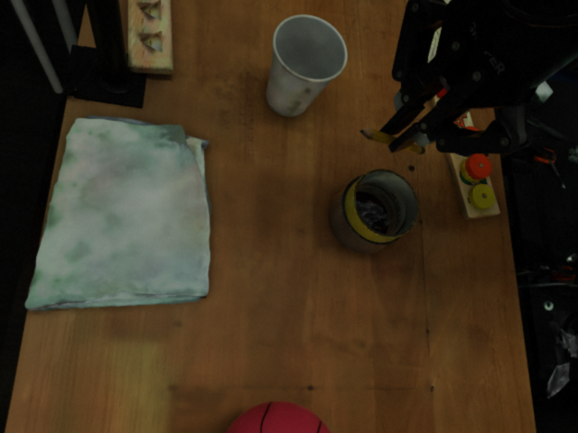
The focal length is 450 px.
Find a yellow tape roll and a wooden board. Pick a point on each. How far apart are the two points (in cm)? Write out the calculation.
Yellow tape roll: at (382, 176), depth ~ 54.4 cm
Wooden board: at (144, 18), depth ~ 56.9 cm
Offset in the image plane ~ 35.5 cm
Depth offset = 56.9 - 54.4 = 2.5 cm
Straight-line distance = sqrt(offset in the image plane**2 + depth offset**2) = sqrt(35.5**2 + 2.5**2) = 35.6 cm
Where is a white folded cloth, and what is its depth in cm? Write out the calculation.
Position in the image: (96, 225)
Edge pixels: (115, 306), (127, 118)
Size in the image = sqrt((127 - 115)**2 + (306 - 118)**2) = 188 px
Actual size ~ 21.5 cm
Depth = focal length * actual size / size in the image = 450 * 21.5 / 188 = 51.5 cm
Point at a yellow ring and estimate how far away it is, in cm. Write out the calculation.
Position in the image: (484, 204)
Edge pixels: (476, 185), (487, 208)
Size in the image = sqrt((487 - 476)**2 + (208 - 185)**2) = 25 px
Actual size ~ 3.5 cm
Depth = focal length * actual size / size in the image = 450 * 3.5 / 25 = 63.0 cm
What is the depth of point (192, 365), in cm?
48.6
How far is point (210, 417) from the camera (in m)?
0.476
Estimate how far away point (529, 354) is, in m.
1.562
